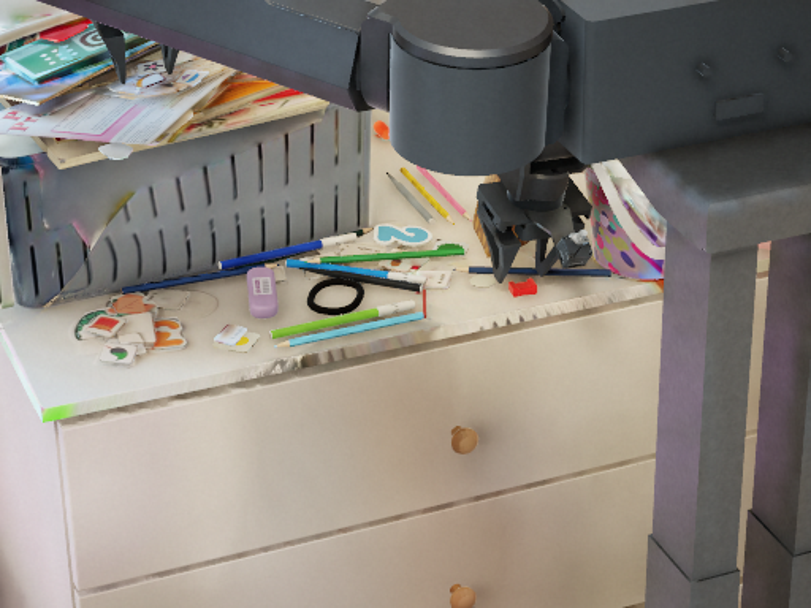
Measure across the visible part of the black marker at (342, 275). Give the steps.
Actual size ≈ 13.5 cm
Endpoints: (299, 268), (422, 288)
Size in pixels = sqrt((422 - 299)^2 + (288 - 268)^2) = 125 px
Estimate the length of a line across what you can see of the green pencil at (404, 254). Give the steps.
Actual size ≈ 17.0 cm
Endpoints: (304, 261), (463, 251)
Size in pixels = sqrt((463 - 304)^2 + (261 - 251)^2) = 159 px
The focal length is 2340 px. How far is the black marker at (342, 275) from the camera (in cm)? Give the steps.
Depth = focal length * actual size / size in pixels = 2340 * 13.5 / 125 = 252.7 cm
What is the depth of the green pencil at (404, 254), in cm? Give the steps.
Depth = focal length * actual size / size in pixels = 2340 * 17.0 / 159 = 250.2 cm
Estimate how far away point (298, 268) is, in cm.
244.7
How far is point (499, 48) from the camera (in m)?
1.70
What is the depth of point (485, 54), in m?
1.69
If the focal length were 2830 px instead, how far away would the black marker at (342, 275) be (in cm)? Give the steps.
Depth = focal length * actual size / size in pixels = 2830 * 13.5 / 125 = 305.6 cm
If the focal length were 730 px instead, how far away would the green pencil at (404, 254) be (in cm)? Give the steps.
Depth = focal length * actual size / size in pixels = 730 * 17.0 / 159 = 78.1 cm
